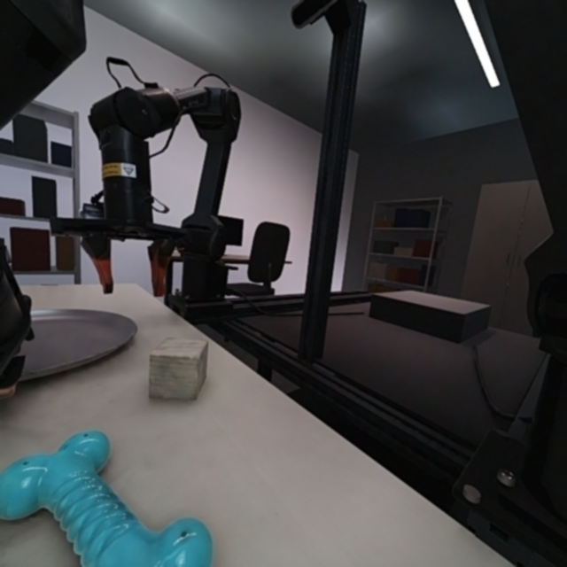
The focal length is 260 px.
> Nearer to camera: the plain wooden block @ x=169, y=381, or the turquoise toy bone @ x=42, y=480?
The turquoise toy bone.
> In this picture, how far from the camera is the black wire @ x=480, y=377? A rough figure will do.
0.41 m.
> Tell me the distance from the camera to point x=157, y=530. A rough figure will do.
0.15 m.
> Depth check: which is nearer the camera, point x=522, y=417 or point x=458, y=337?
Point x=522, y=417.
> How far apart, point to point, are the plain wooden block @ x=169, y=381 and the black wire @ x=480, y=377? A rough figure will do.
0.45 m.
> What's the z-distance of point x=317, y=424 from the camera? A rough figure will do.
0.26 m.
